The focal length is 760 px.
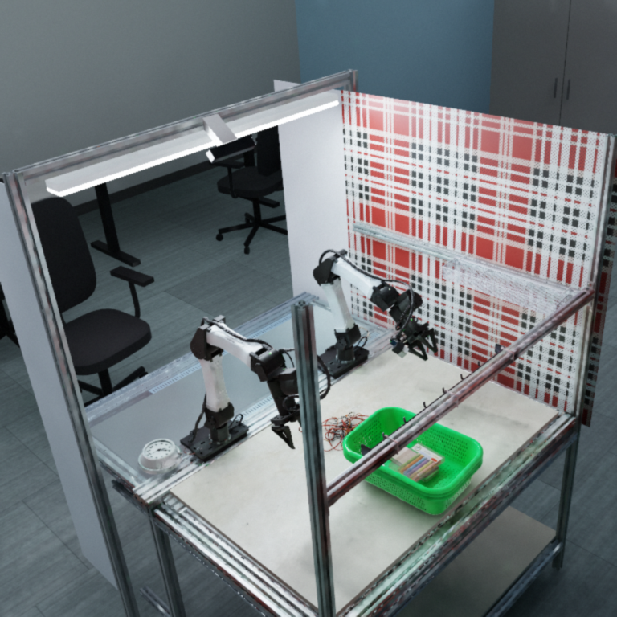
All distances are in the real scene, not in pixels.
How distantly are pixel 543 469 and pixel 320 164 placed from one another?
142.3 centimetres

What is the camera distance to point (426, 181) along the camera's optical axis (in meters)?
2.657

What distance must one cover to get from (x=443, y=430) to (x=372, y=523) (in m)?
0.363

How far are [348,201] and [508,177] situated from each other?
0.747m

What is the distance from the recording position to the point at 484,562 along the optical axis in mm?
2752

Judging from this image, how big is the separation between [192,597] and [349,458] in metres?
1.095

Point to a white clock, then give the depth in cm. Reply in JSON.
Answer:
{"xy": [157, 455], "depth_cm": 240.4}

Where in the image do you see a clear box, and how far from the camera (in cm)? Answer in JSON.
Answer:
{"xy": [415, 459], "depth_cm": 227.5}

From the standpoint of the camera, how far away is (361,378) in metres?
2.786

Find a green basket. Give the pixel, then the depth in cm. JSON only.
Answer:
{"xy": [435, 507], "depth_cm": 213.2}

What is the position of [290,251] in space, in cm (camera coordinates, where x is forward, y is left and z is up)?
(338.1, 8.1, 25.2)

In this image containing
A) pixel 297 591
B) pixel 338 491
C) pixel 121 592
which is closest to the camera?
pixel 338 491

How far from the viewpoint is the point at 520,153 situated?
2.341 m

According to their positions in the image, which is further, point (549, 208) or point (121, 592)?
point (121, 592)

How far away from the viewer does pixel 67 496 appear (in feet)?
9.519

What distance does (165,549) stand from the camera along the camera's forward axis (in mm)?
2463

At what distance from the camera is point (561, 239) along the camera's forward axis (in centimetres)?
236.0

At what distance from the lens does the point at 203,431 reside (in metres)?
2.549

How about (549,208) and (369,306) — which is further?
(369,306)

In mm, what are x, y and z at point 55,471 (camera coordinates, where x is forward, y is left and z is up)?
(3624, 1207, -777)
